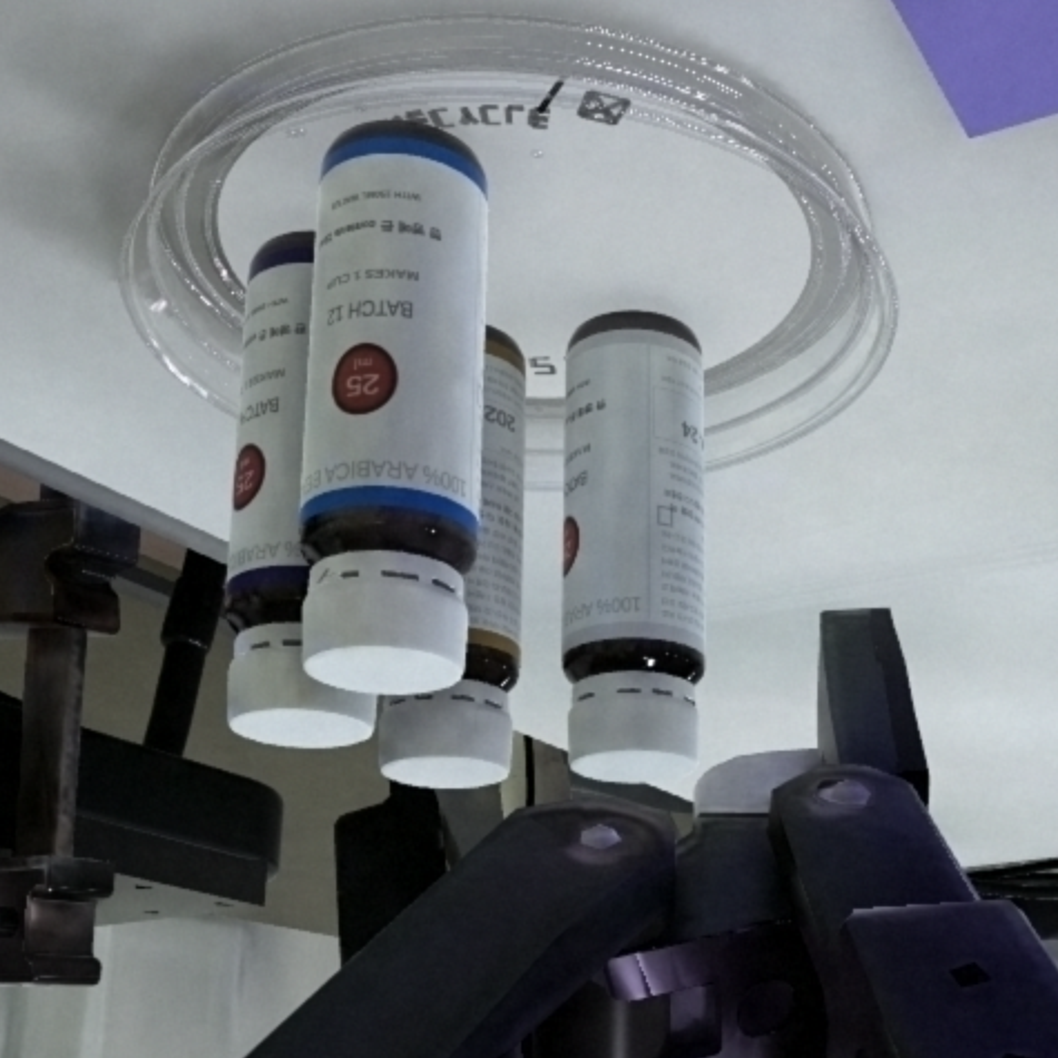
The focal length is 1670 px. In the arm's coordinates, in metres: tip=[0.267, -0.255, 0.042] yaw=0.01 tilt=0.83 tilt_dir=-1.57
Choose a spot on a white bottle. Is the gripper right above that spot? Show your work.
White bottle: at (399, 364)
Where the gripper would land: above the picture
Offset right in the picture ≈ -0.074 m
Offset up in the picture ≈ -0.039 m
Picture right, in the arm's axes = (cos(yaw), sin(yaw)) = (cos(0.01), sin(0.01)) = (1.000, 0.010)
Picture up, in the arm's axes = (-sin(yaw), cos(yaw)) = (-0.010, 1.000)
Move = offset right × picture right + offset up × picture up = -0.074 × (1.000, 0.010) + (-0.039) × (-0.010, 1.000) = (-0.074, -0.040) m
Goal = tip + move = (0.267, -0.255) + (-0.074, -0.040) = (0.193, -0.295) m
Distance to move = √((-0.074)² + (-0.040)²) = 0.084 m
Lined up (within 0.02 m)? 0.084 ≥ 0.02, so no
